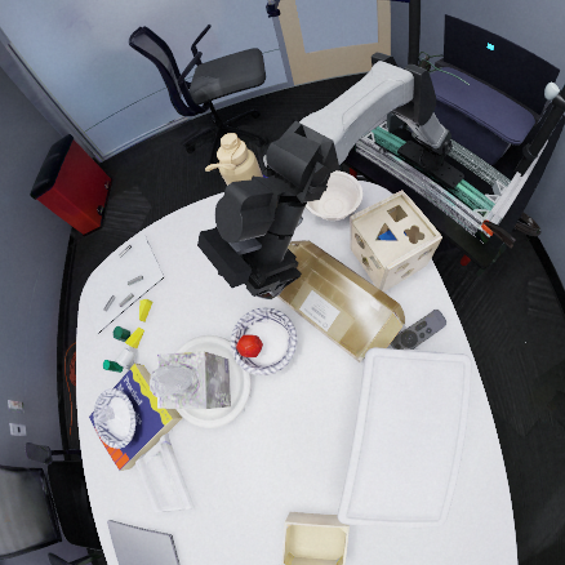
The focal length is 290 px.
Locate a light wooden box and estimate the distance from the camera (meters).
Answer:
(319, 541), 0.459 meters

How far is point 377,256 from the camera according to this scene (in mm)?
543

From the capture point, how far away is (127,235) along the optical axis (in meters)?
1.903

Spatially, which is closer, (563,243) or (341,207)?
(341,207)

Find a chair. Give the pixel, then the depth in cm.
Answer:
[72,475], 89.3 cm

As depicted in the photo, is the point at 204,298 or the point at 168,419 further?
the point at 204,298

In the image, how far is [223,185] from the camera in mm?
1865

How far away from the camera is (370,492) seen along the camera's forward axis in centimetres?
39.8

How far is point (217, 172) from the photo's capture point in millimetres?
1928

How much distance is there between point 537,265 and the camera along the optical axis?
1226mm

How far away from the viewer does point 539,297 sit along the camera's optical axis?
1.164 metres

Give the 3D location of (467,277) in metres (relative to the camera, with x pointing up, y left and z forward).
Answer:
(0.019, -0.964, 1.309)

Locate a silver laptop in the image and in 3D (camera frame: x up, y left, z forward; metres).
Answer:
(148, 563), at (-0.759, 0.367, 0.466)

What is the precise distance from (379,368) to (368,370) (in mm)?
22

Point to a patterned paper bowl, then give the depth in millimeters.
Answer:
[107, 404], 620 millimeters

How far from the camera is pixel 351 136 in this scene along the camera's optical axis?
336 mm

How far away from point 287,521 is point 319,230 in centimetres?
68.6

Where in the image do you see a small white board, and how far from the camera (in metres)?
[124,270], 0.824 metres

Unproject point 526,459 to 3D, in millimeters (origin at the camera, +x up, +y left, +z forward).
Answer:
(-898, -1206, 891)

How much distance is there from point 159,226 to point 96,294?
1.017ft

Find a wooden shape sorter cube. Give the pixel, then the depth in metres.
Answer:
[383, 275], 0.559 metres

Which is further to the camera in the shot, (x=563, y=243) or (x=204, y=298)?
(x=563, y=243)

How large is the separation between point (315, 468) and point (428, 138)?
751 mm
